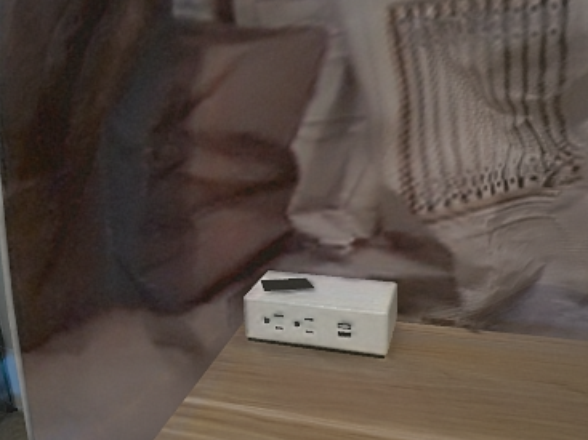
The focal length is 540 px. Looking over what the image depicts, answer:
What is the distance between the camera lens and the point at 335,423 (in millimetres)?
417

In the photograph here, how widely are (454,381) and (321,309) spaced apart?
0.13m

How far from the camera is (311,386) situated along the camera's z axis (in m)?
0.46

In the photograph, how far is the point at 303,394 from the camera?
17.83 inches

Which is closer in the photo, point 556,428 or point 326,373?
point 556,428

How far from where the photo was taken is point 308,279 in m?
0.56

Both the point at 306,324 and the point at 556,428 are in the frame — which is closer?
the point at 556,428

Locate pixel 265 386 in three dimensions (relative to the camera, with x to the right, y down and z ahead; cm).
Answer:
(-2.5, 14.3, 46.6)

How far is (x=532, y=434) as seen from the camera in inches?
15.64

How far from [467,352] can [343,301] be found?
0.406 feet

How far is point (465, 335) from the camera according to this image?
533 mm

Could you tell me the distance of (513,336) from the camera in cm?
52.7

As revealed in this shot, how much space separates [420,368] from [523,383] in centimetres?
8.5

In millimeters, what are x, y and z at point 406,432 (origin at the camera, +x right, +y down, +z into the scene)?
(84, 159, 404)

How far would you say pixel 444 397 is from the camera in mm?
442

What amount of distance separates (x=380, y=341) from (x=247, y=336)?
5.18 inches

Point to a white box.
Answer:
[354,324]

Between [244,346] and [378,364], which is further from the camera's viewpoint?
[244,346]
